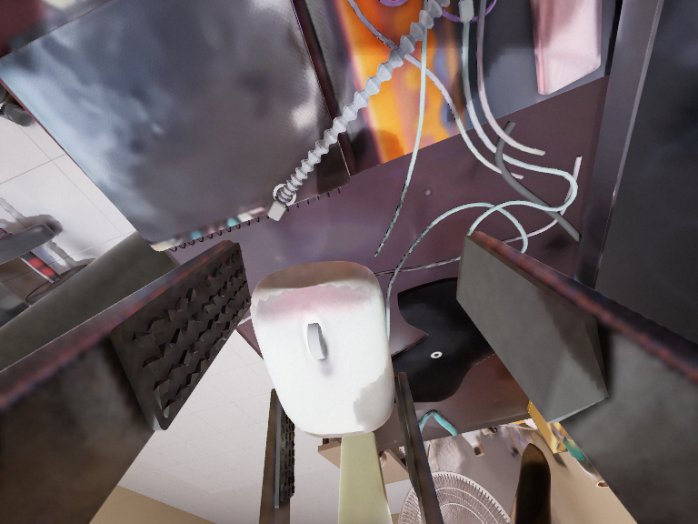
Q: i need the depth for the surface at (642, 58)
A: approx. 151 mm
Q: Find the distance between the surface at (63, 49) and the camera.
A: approx. 148 mm
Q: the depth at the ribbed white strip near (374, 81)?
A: approx. 153 mm
